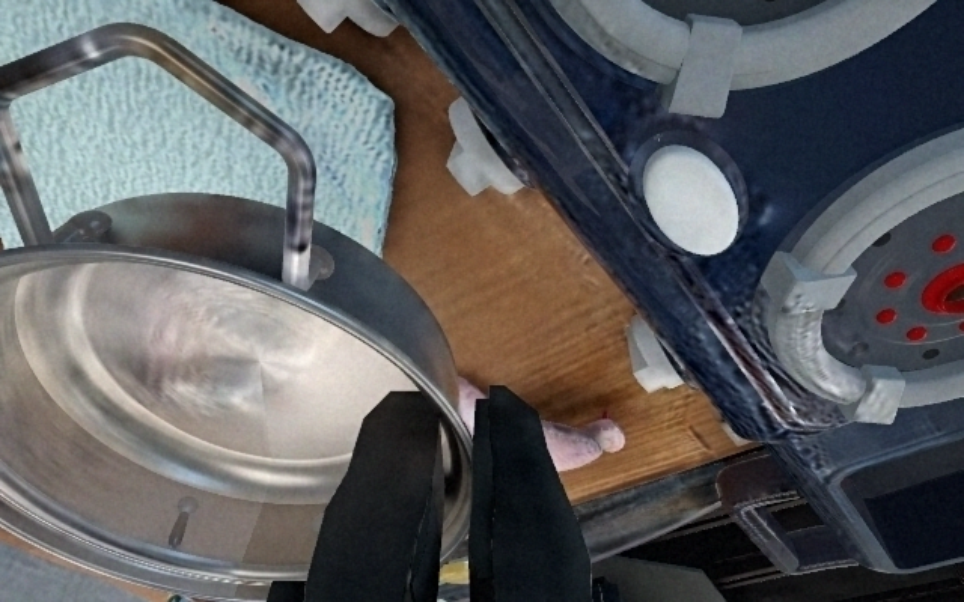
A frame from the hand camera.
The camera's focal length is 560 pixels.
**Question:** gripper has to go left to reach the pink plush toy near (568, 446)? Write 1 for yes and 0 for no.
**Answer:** 0

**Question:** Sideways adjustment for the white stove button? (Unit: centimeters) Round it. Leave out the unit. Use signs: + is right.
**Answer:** +5

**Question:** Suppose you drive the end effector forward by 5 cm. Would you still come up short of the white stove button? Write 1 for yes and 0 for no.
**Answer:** 0

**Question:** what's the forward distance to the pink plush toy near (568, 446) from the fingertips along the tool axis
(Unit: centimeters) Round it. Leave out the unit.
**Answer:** 6

